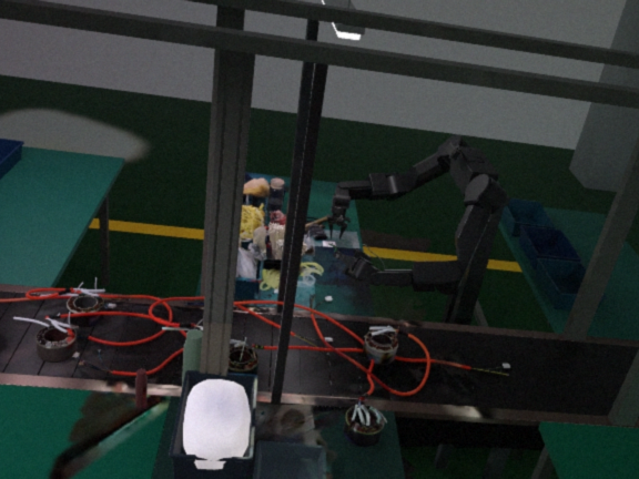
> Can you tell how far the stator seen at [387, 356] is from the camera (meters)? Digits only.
2.32
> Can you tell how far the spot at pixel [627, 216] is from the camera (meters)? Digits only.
2.35
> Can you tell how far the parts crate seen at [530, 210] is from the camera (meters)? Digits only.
3.56
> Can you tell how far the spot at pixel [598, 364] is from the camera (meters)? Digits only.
2.51
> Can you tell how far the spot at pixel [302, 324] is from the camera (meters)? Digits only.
2.49
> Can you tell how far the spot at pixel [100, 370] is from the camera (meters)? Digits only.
2.15
